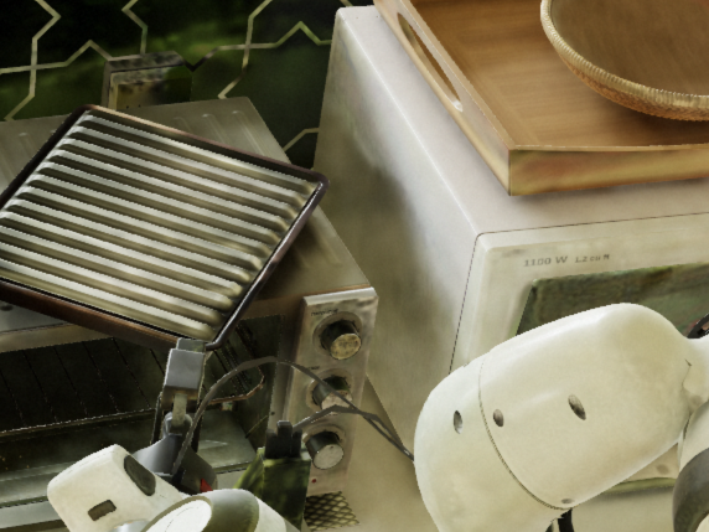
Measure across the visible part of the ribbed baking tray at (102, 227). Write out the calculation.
Physical size ~ 23.9 cm
Edges: (6, 187), (272, 272)
Size in pixels = sqrt((272 - 6)**2 + (272 - 187)**2) = 279 px
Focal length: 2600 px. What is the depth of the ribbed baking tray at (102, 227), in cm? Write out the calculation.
Depth = focal length * physical size / size in pixels = 2600 * 23.9 / 279 = 222.7 cm
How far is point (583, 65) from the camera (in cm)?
228.5
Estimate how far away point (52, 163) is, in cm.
220.6
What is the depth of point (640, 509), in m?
2.385
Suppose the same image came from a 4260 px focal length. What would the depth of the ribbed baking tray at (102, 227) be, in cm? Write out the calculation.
Depth = focal length * physical size / size in pixels = 4260 * 23.9 / 279 = 364.9 cm
